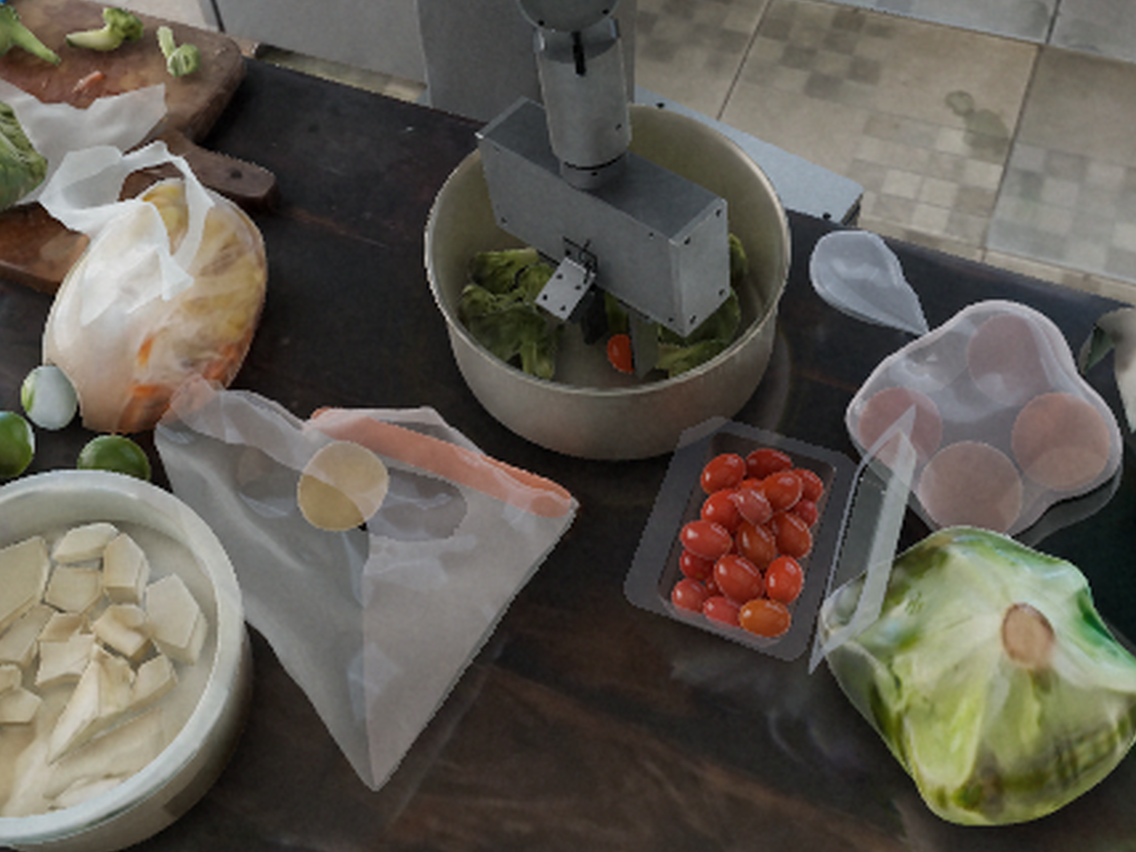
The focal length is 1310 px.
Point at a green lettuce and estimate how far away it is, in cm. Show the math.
Position in the image: (1004, 691)
Edges: (894, 754), (1090, 592)
Size in pixels = √((1090 − 894)² + (754 − 592)²) = 254 px
True size ≈ 14.0 cm
Distance = focal length × true size / size in pixels = 1310 × 14.0 / 254 = 72.2 cm
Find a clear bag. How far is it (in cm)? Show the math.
Position in the image: (354, 630)
Edges: (159, 420), (480, 649)
Size in pixels = √((480 − 159)² + (649 − 420)²) = 394 px
True size ≈ 24.2 cm
Distance = focal length × true size / size in pixels = 1310 × 24.2 / 394 = 80.5 cm
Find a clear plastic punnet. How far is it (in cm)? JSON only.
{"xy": [866, 550], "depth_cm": 79.9}
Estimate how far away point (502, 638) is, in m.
0.834
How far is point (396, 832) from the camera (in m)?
0.775
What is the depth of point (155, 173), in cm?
105.2
